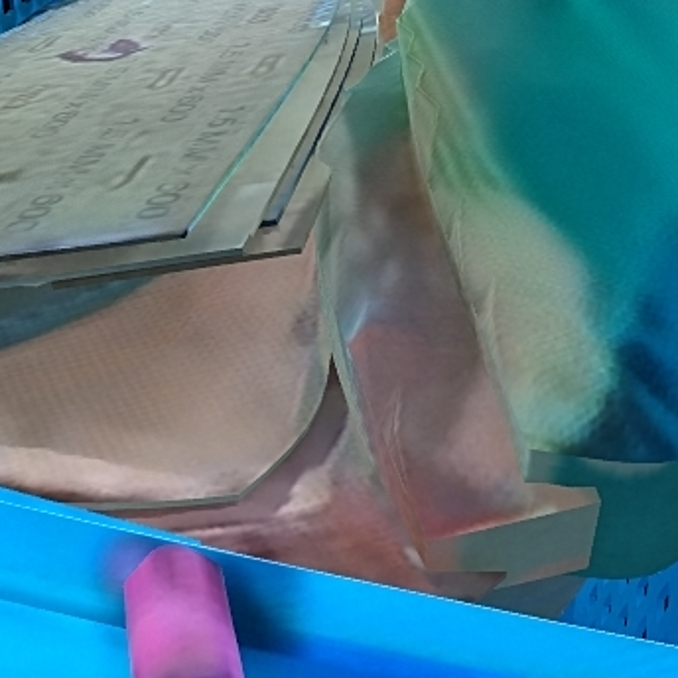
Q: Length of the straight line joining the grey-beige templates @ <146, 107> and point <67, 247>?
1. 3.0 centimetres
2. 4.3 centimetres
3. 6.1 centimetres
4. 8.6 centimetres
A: 4. 8.6 centimetres
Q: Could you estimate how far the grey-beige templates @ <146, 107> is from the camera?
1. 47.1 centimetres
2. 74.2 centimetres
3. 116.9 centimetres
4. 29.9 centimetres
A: 4. 29.9 centimetres
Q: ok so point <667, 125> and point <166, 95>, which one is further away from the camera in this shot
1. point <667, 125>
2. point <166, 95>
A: 2. point <166, 95>
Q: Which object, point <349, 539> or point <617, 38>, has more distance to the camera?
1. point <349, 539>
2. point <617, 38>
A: 2. point <617, 38>
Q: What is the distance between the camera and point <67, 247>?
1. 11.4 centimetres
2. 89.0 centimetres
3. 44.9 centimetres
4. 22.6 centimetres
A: 4. 22.6 centimetres
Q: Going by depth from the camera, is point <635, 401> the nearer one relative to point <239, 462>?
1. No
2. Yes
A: 2. Yes
